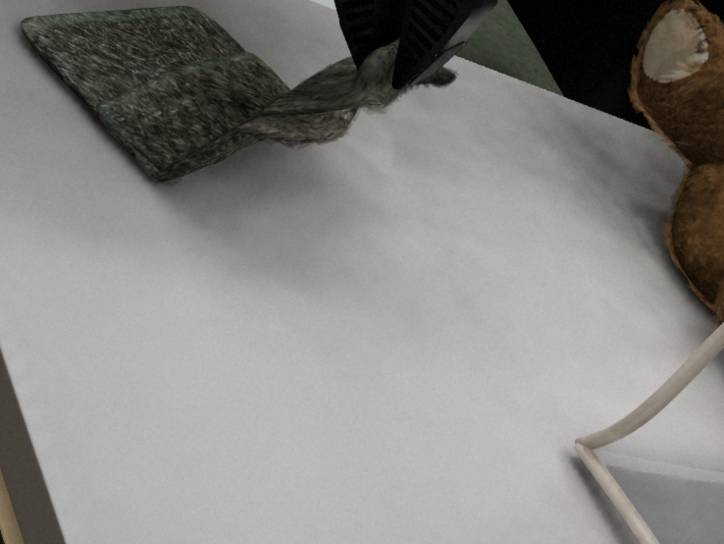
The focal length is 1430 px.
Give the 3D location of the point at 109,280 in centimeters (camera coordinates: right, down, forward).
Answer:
(-8.5, 0.3, 48.8)

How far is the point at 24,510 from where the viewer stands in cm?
41.2

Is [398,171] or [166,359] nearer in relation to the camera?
[166,359]

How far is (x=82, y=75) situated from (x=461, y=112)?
0.920 ft

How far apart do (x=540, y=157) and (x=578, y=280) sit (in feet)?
0.348

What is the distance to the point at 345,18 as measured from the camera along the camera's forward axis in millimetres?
552

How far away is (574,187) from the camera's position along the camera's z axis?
2.684 feet

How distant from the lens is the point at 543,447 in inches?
23.51

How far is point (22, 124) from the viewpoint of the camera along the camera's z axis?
51.7 cm

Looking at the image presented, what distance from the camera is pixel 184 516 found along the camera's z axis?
43.2 centimetres

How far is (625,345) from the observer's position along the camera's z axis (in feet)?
2.356

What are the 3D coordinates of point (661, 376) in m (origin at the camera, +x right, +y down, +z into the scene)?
(0.152, 0.053, 0.721)

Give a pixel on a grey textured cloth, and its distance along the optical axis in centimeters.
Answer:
(136, 56), 59.1 centimeters

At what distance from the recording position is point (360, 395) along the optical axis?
53.6 cm

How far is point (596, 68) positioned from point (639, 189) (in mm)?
1331

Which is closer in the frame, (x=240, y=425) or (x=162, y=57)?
(x=240, y=425)

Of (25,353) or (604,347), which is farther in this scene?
(604,347)

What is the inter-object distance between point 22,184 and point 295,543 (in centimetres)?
15.4
